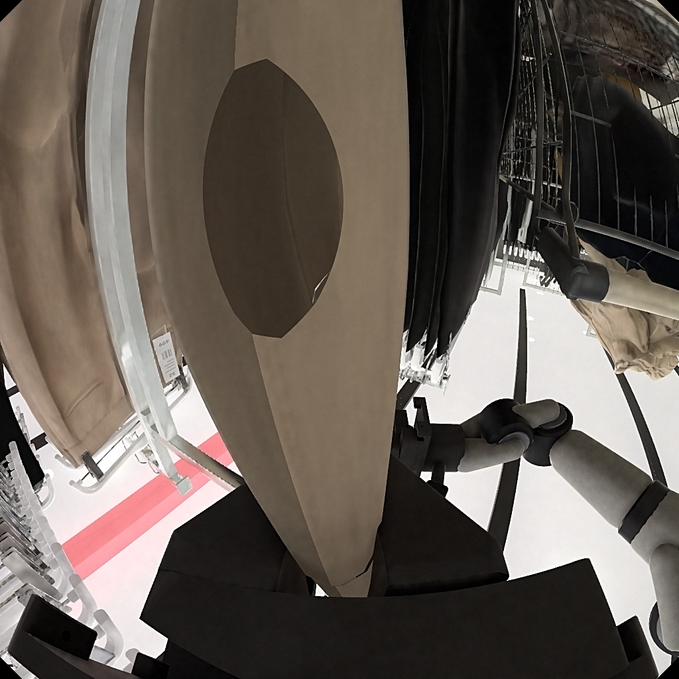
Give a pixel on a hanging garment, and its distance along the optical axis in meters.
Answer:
(428,343), 0.441 meters

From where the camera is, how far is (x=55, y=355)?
12.39 inches

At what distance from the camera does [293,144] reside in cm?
14.4

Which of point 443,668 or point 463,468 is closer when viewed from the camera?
point 443,668

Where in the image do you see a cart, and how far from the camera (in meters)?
[661, 302], 0.177 meters

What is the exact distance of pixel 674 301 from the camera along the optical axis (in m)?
0.172

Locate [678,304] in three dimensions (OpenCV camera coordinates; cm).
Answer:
(30.5, -3.2, 17.0)

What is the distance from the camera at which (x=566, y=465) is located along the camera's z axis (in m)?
0.258

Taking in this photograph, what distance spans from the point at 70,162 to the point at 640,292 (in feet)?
2.129

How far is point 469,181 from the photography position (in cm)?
36.0

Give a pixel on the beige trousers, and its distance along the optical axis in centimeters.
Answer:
[241, 120], 5.8 centimeters

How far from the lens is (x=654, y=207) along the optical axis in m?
0.229

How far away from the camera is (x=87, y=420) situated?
37.9cm

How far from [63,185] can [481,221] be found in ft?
1.961

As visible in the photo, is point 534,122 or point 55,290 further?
point 534,122

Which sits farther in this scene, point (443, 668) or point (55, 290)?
point (55, 290)

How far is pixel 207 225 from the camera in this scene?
0.129ft

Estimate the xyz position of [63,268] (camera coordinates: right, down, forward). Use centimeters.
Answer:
(-37.2, -9.5, 31.1)

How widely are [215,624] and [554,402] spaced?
37.4cm

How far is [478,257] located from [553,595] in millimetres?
522
